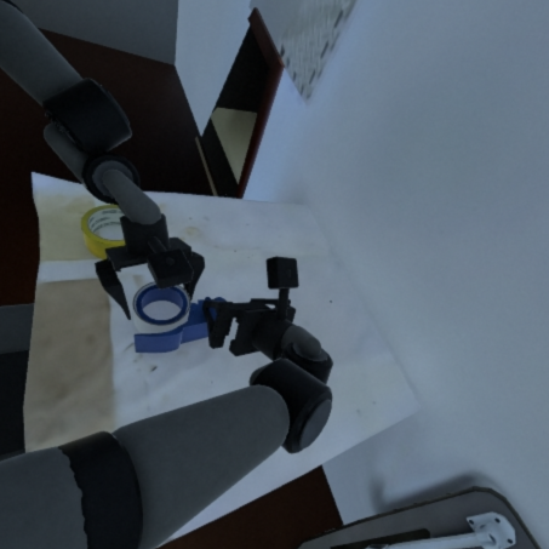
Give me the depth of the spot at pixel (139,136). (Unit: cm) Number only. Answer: 158
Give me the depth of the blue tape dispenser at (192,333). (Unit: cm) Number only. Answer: 44
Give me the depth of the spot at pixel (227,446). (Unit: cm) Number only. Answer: 17
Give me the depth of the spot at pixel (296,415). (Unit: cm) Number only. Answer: 22
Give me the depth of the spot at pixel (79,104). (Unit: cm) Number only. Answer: 30
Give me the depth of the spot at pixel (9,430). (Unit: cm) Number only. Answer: 54
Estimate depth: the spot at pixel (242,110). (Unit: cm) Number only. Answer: 115
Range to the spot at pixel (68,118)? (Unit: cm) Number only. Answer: 30
